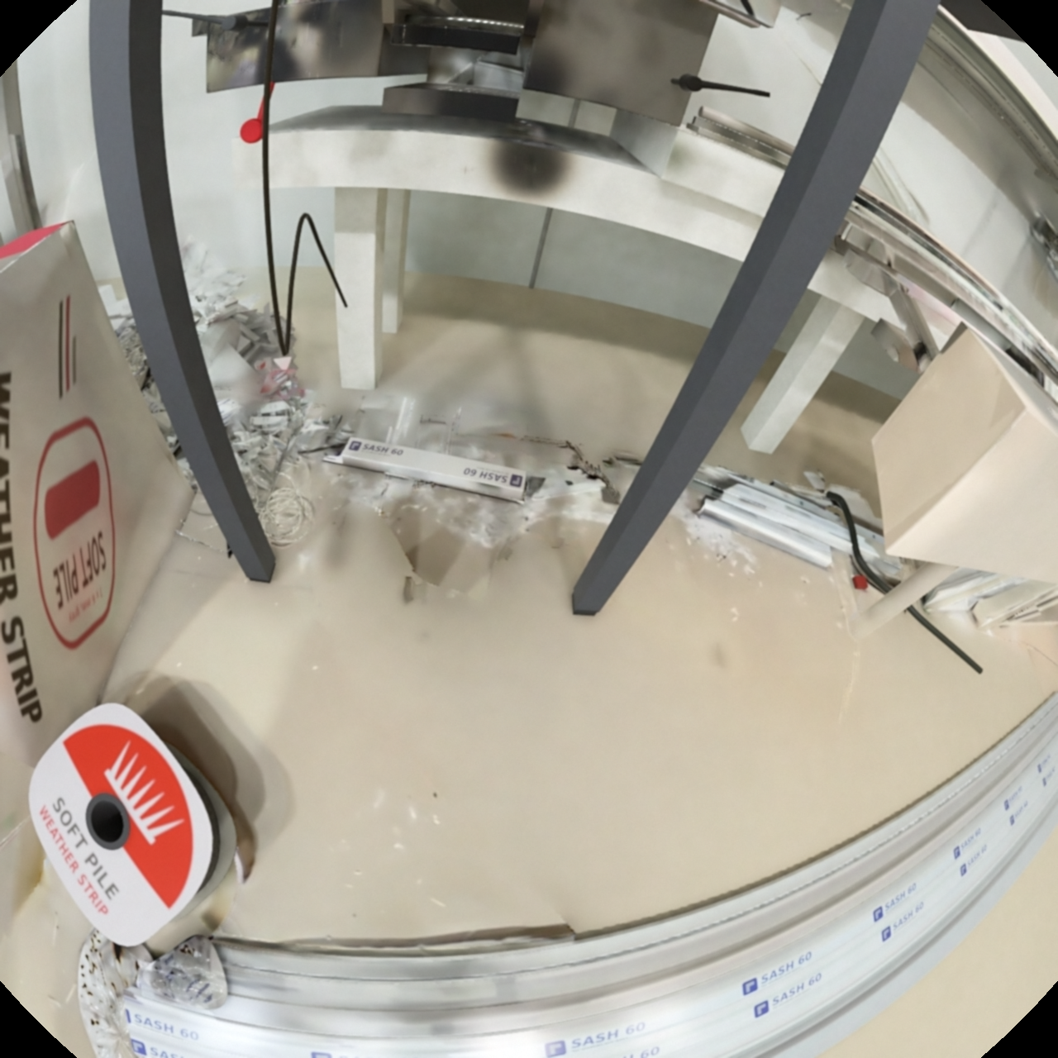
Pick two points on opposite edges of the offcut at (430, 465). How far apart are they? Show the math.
Actual span ~ 35.1 cm
Endpoints: (344, 448), (523, 485)
Apparent span = sqrt((523 - 344)**2 + (485 - 448)**2) = 183 px
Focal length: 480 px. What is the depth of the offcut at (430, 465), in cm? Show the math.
Distance = focal length * actual span / apparent span = 480 * 35.1 / 183 = 92.1 cm
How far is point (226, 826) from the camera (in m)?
0.469
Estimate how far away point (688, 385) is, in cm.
44.3
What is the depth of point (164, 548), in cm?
67.2
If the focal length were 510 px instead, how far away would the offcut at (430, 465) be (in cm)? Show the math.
Distance = focal length * actual span / apparent span = 510 * 35.1 / 183 = 97.8 cm
